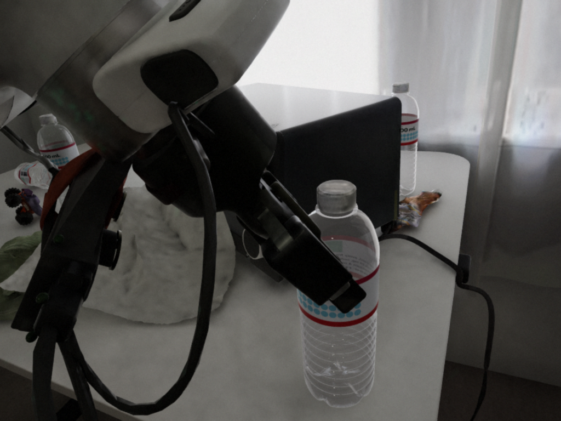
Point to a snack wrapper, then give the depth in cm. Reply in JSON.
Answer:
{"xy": [412, 204], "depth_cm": 66.3}

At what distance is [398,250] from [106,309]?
1.297 ft

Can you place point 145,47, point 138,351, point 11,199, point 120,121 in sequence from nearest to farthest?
1. point 145,47
2. point 120,121
3. point 138,351
4. point 11,199

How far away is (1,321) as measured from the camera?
520mm

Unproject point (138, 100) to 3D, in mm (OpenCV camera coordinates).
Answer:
(-61, -48, 172)

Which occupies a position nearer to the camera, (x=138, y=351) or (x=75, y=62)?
(x=75, y=62)

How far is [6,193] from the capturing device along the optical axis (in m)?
0.787

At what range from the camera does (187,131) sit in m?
0.160

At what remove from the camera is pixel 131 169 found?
3.433 feet

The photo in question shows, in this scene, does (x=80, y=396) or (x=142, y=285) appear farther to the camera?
(x=142, y=285)

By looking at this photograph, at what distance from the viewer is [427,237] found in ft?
1.951

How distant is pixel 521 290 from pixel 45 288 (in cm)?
121.7

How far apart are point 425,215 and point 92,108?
580 mm

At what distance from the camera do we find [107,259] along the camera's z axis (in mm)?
207

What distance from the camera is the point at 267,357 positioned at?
0.418 meters

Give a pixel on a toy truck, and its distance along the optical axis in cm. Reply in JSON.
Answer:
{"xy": [23, 197], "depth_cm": 78.2}

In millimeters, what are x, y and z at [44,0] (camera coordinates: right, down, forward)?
(-93, -82, 156)

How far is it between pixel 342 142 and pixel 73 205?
13.91 inches

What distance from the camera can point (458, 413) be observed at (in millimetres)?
1134
